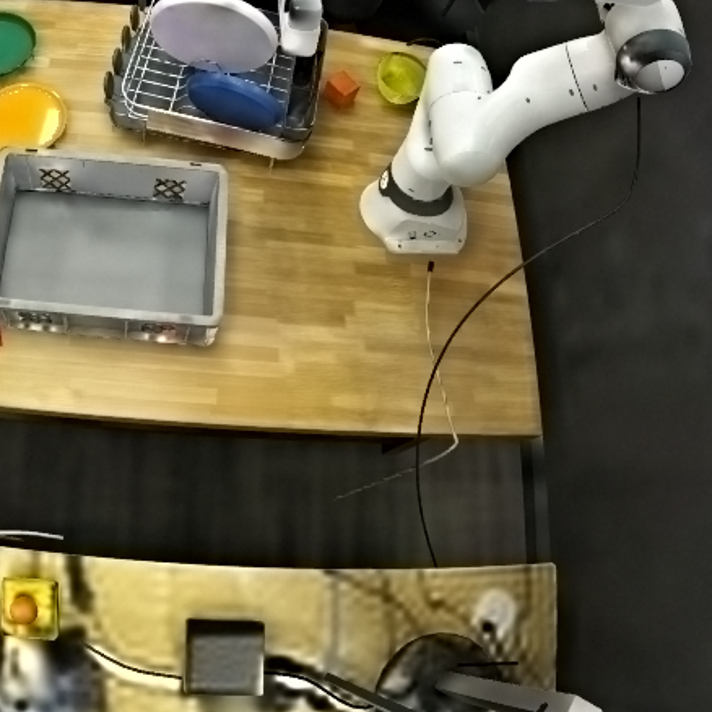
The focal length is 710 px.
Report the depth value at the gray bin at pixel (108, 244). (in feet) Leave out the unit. 3.9
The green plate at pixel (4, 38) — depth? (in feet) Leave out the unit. 4.1
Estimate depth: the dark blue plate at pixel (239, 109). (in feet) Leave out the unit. 3.9
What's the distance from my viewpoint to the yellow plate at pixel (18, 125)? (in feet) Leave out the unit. 3.9
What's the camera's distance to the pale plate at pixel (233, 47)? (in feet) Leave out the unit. 4.0
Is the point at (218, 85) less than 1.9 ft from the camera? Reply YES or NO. NO
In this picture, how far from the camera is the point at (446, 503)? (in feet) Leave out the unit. 6.6
